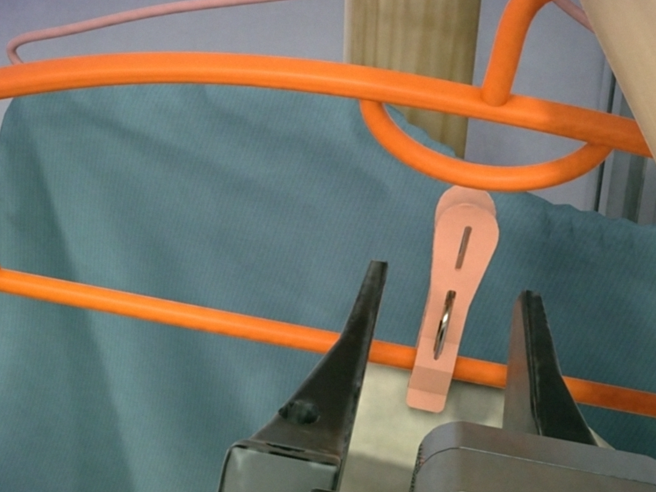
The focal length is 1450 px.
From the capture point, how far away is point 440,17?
50.5cm

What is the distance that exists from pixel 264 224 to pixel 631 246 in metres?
0.15

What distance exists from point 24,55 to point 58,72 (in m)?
0.41

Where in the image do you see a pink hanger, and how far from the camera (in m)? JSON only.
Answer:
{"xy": [132, 15], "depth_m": 0.511}

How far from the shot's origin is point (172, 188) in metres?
0.56

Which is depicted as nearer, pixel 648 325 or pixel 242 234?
pixel 648 325

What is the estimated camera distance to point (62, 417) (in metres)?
0.68

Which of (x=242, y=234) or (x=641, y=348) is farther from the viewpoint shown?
(x=242, y=234)

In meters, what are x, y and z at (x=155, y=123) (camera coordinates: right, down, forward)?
(-0.063, -0.045, 0.533)

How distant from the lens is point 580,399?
1.362ft

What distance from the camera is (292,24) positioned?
2.525 ft

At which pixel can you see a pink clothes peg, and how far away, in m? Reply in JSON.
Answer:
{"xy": [449, 301], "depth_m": 0.405}

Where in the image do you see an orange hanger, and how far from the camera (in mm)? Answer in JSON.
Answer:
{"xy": [476, 105], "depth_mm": 350}

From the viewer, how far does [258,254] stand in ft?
1.81

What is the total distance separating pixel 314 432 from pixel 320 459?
0.03 meters

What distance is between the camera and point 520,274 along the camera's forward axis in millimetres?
486

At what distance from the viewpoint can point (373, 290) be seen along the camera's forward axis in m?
0.36

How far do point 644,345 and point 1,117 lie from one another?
1.353ft

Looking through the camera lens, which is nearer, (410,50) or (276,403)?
(410,50)

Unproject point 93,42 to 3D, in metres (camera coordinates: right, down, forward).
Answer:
(-0.122, -0.106, 0.753)
